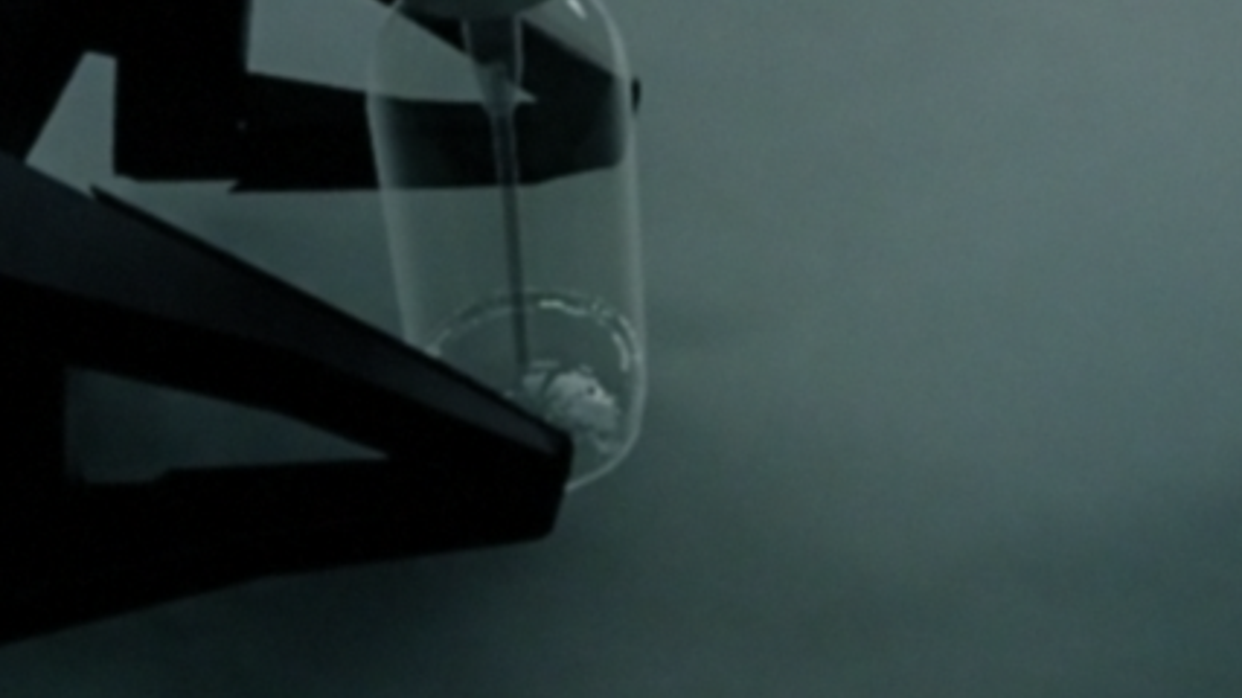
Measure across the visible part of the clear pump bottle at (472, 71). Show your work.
True span: about 3.1 cm
Edge pixels: (366, 77), (628, 63)
Span in pixels = sqrt((628 - 366)^2 + (77 - 63)^2) = 262 px
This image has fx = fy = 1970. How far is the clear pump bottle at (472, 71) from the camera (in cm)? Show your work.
Depth = focal length * true span / span in pixels = 1970 * 3.1 / 262 = 23.3 cm
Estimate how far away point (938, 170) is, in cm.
31.3
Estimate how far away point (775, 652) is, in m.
0.248
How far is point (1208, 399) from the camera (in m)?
0.271
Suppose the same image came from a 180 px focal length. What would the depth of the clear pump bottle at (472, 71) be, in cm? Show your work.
Depth = focal length * true span / span in pixels = 180 * 3.1 / 262 = 2.1 cm
